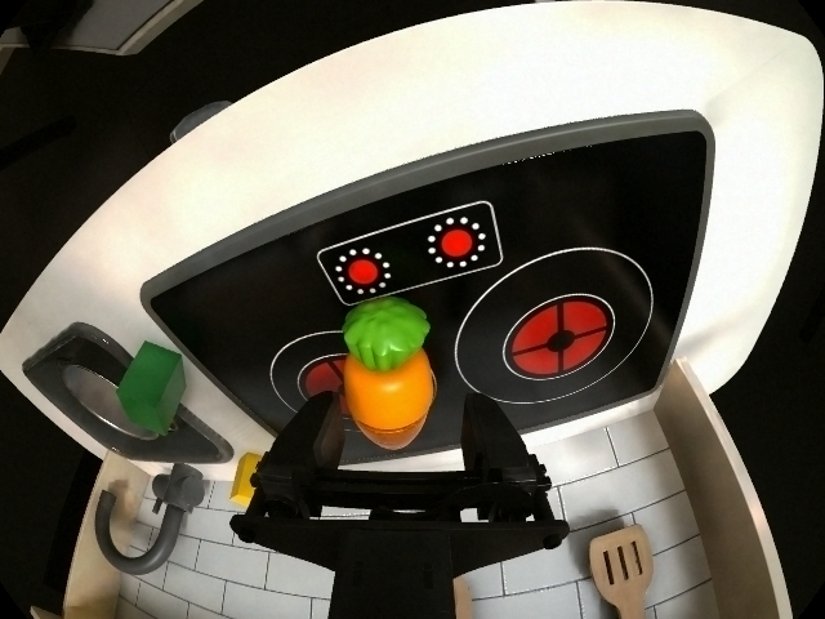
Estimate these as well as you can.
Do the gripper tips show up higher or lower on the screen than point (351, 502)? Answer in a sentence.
In the image, the gripper tips appear higher than point (351, 502).
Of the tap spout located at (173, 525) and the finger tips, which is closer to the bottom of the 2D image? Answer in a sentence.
The tap spout located at (173, 525) is nearer the bottom of the 2D image than the finger tips.
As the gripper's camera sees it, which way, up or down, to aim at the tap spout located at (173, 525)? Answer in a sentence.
To face the tap spout located at (173, 525) head-on, the arm should shift in its camera frame down.
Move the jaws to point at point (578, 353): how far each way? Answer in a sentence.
To line the gripper up with point (578, 353), it should move 3.6in to the right and 0.4in up.
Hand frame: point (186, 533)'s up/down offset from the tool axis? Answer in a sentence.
In the wrist camera image, the vertical offset of point (186, 533) from the gripper's pointing line is 9.0in down.
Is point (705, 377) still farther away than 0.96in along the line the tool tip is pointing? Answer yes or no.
yes
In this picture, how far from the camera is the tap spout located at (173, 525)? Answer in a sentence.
The camera depth at the tap spout located at (173, 525) is 9.1in.
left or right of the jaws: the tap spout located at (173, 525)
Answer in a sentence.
The tap spout located at (173, 525) lies to the gripper's left.
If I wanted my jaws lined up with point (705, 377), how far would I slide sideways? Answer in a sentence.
Lining my fingers up with point (705, 377) takes a sideways move of 9.6in to the right.
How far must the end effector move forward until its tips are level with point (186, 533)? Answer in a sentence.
Ignoring sideways offset, point (186, 533) is ahead of the fingertips along the gripper's axis by 1.6in.
